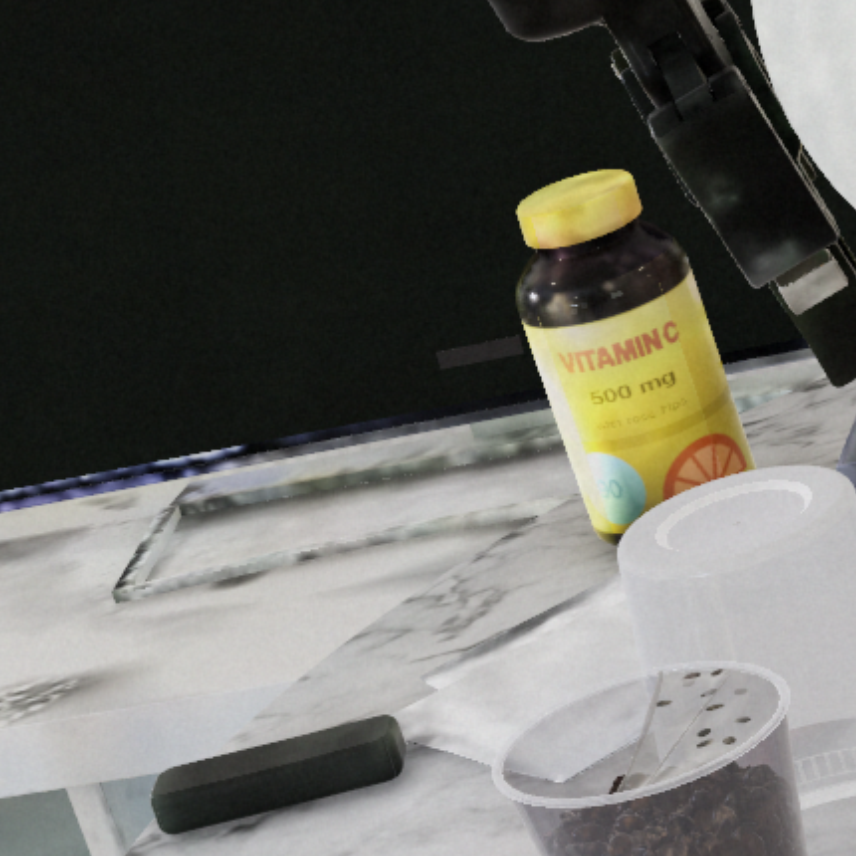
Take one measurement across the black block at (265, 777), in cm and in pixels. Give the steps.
Real size ≈ 10.7 cm
Endpoints: (151, 806), (406, 743)
Apparent size = √((406 - 151)² + (806 - 743)²) = 263 px
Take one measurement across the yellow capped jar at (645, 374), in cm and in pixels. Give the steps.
Real size ≈ 7.8 cm
Endpoints: (551, 407), (716, 350)
Apparent size = √((716 - 551)² + (407 - 350)²) = 175 px
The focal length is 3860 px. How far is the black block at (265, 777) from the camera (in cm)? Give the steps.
Depth = focal length · real size / apparent size = 3860 · 10.7 / 263 = 157.0 cm
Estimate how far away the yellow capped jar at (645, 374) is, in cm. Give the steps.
Depth = focal length · real size / apparent size = 3860 · 7.8 / 175 = 172.0 cm
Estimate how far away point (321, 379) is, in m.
2.318
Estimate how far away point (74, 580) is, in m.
2.369
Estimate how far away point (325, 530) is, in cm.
232.2
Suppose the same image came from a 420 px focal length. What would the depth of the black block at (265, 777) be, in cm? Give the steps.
Depth = focal length · real size / apparent size = 420 · 10.7 / 263 = 17.1 cm
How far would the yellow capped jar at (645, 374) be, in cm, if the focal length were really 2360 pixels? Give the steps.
Depth = focal length · real size / apparent size = 2360 · 7.8 / 175 = 105.2 cm
